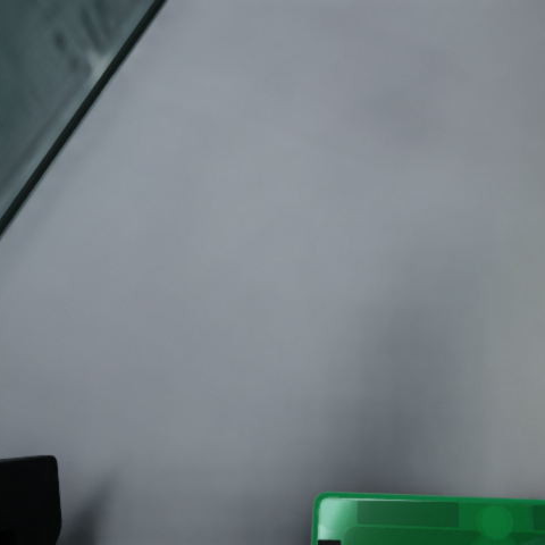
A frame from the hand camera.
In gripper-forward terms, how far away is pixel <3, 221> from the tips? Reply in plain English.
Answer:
Close to 2.1 inches.
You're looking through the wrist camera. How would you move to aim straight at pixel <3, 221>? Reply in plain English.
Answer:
The offset is 3.3 inches to the left and 1.7 inches up.
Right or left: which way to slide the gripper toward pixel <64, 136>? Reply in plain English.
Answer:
Looks like left.
